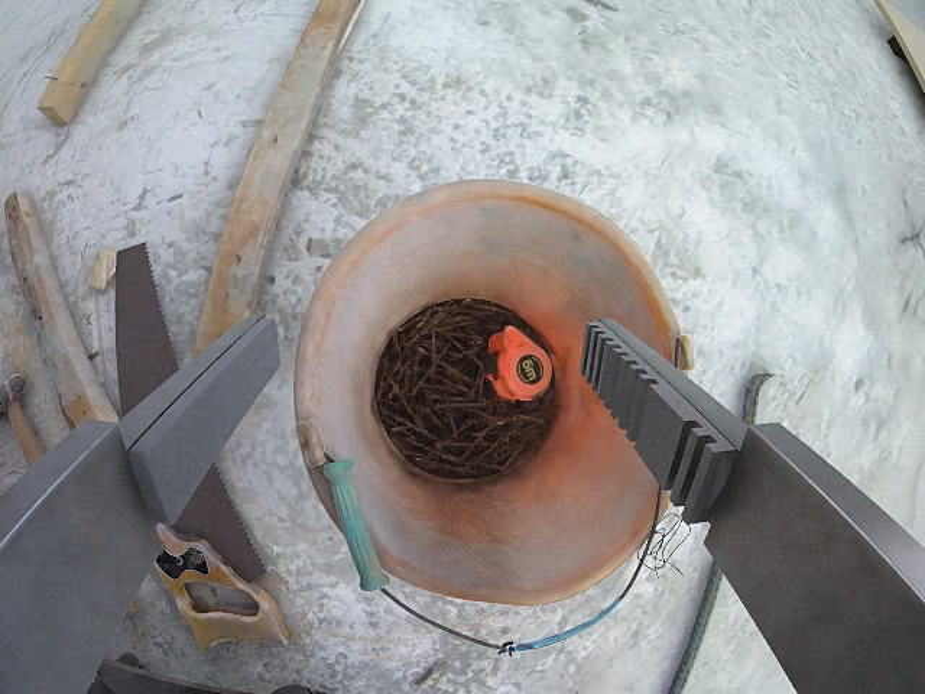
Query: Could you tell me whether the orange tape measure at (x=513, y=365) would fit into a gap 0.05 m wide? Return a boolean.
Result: false
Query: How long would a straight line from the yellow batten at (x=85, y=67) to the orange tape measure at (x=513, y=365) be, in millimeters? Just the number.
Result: 723
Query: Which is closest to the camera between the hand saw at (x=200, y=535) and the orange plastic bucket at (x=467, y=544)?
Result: orange plastic bucket
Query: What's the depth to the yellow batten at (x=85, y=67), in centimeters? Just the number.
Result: 40.6
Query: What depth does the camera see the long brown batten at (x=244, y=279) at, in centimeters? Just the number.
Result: 42.0
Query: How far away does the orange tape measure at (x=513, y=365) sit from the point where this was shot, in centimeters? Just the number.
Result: 42.3
